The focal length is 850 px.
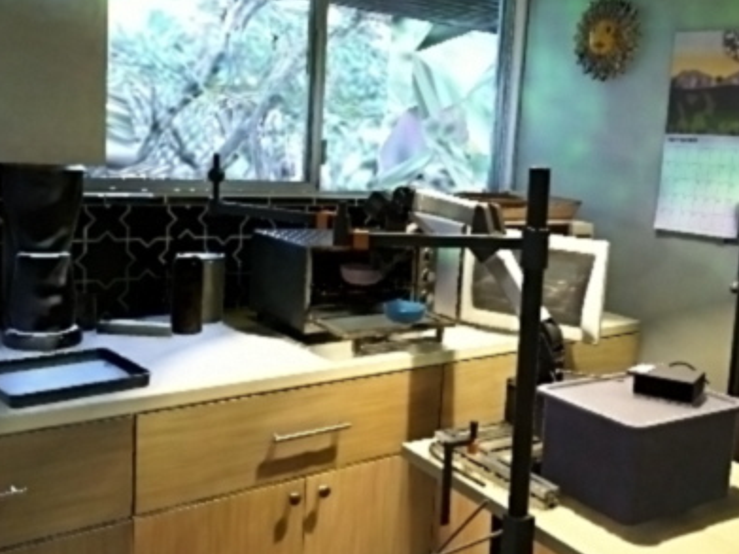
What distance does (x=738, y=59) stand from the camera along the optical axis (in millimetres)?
2324

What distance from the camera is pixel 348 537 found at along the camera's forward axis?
2143mm

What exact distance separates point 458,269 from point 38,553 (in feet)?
4.151

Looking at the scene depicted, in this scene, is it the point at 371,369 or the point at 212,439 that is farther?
the point at 371,369

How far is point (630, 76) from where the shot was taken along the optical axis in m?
2.664

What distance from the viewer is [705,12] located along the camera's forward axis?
7.918ft

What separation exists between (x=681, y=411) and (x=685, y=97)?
1243mm

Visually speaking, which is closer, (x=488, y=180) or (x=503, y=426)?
(x=503, y=426)

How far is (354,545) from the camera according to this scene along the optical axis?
84.95 inches

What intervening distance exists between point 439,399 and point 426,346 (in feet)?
0.469

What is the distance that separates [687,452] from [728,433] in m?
0.126

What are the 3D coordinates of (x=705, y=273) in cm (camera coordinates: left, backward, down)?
(-102.4, -246.5, -1.0)

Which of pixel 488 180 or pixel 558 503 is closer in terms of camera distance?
pixel 558 503

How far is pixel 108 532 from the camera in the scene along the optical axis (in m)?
1.791

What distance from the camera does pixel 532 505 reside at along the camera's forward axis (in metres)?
1.642

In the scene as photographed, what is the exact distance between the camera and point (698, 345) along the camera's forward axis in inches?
98.51

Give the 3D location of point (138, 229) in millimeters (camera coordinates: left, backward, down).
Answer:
(606, -2383, -128)
